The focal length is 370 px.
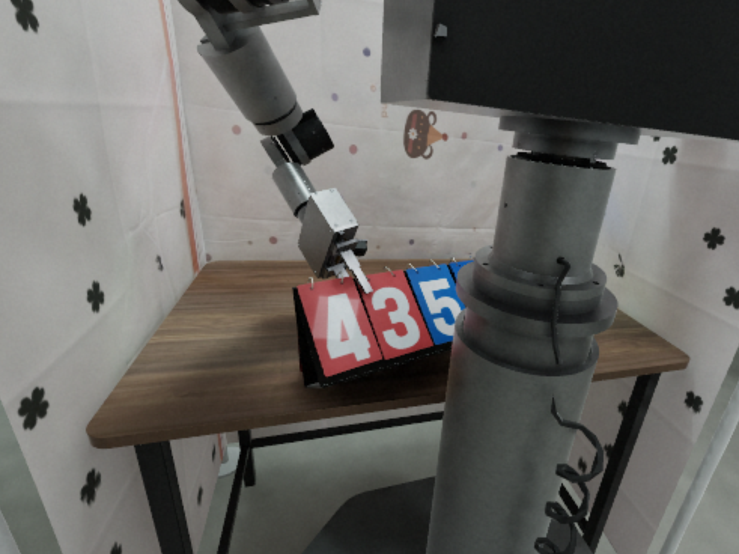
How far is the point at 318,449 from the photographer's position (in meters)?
1.428

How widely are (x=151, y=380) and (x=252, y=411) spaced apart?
172 millimetres

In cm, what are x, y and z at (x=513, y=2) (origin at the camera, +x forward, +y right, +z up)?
(19.5, 8.3, 15.6)

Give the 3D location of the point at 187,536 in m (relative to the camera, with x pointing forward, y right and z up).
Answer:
(0.688, -0.273, -0.414)

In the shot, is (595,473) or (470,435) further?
(470,435)

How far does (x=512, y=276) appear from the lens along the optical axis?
327 millimetres

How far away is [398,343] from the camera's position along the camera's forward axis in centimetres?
55.6

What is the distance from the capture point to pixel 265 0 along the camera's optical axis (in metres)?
0.467

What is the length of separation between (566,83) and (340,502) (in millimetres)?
1322

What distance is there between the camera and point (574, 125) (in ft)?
0.838

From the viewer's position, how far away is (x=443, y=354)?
669 mm

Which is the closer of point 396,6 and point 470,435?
point 396,6

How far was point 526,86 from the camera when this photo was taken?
213 mm

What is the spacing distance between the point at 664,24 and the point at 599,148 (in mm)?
89

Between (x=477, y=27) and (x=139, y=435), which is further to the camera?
(x=139, y=435)

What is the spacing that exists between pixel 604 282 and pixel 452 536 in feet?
1.181

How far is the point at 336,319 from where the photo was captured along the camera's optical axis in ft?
1.815

